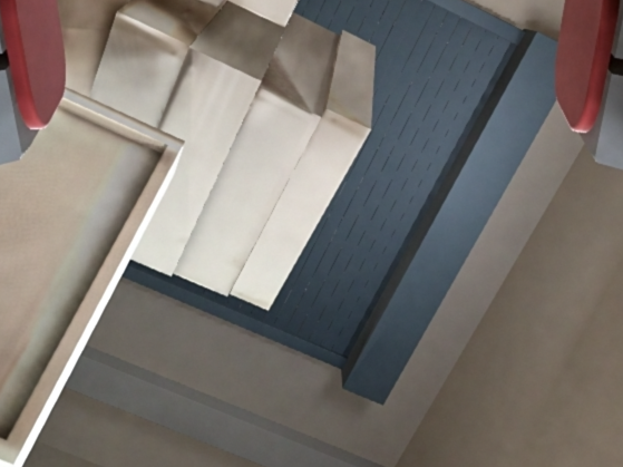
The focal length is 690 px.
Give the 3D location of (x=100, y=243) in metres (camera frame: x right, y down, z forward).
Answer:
(-0.119, 0.005, 0.395)

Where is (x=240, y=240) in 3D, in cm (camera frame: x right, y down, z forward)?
(-6.0, 0.5, 58.9)

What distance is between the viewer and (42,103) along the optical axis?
0.398 ft

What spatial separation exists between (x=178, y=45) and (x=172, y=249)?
0.179m

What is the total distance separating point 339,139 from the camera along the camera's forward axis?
1.726 ft

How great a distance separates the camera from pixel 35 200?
15.47 inches

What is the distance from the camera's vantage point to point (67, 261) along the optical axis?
384 millimetres

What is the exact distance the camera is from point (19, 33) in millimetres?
109

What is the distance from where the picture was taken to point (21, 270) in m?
0.374

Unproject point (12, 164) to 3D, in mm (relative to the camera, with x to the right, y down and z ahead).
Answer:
(-172, -40, 398)

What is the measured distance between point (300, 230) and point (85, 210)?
213 millimetres

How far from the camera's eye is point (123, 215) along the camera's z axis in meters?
0.407

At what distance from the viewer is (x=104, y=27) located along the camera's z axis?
508 millimetres

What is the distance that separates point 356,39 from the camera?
67.7 cm
